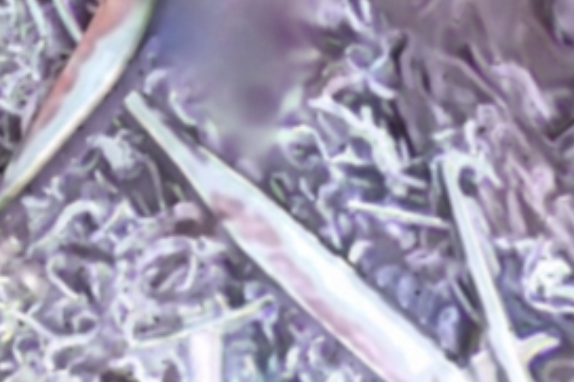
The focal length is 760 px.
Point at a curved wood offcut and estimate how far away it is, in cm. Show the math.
Pixel: (134, 7)
Edge pixels: (59, 74), (102, 99)
Size in pixels = sqrt((102 - 59)^2 + (99 - 74)^2) = 50 px
Actual size ≈ 2.4 cm
Depth = focal length * actual size / size in pixels = 760 * 2.4 / 50 = 36.5 cm
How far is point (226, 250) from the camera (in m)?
0.379
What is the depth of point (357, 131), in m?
0.385
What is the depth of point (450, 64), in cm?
37.7
